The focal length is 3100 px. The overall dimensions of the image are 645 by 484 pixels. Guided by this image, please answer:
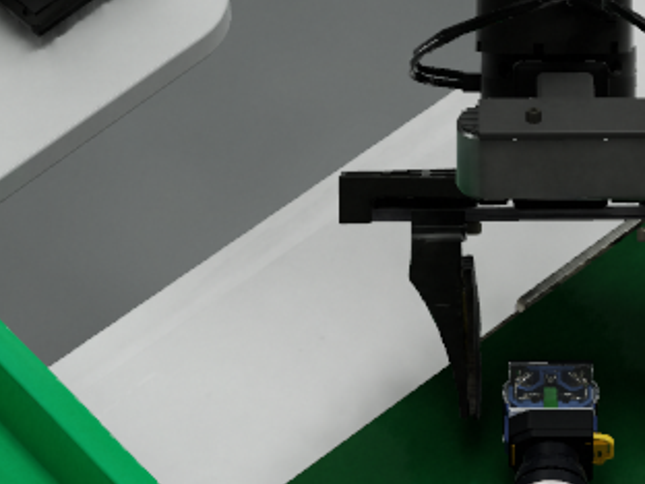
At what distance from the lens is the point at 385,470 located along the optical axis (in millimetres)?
1155

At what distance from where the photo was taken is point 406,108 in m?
2.354

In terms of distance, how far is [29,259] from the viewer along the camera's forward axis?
2.280 m

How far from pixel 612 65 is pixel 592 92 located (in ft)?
0.103

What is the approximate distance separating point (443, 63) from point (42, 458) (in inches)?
47.49

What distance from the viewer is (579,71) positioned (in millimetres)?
1101

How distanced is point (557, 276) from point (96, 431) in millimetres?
188

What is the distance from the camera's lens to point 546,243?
4.290 feet

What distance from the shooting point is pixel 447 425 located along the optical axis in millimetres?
1166

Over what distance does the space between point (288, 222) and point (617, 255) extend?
16.9 cm

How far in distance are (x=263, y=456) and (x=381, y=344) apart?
73 mm

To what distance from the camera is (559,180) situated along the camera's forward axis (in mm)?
1059

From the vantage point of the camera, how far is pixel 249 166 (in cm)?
232.6

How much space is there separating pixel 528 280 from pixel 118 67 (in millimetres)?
221

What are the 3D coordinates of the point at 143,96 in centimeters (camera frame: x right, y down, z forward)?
(-8.0, -6.5, 139.2)

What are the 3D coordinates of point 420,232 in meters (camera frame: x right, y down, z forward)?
(0.036, -0.003, 1.132)

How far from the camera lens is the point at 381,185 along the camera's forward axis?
44.47 inches

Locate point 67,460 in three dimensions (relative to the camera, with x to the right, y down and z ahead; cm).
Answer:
(-9.9, 8.4, 119.8)
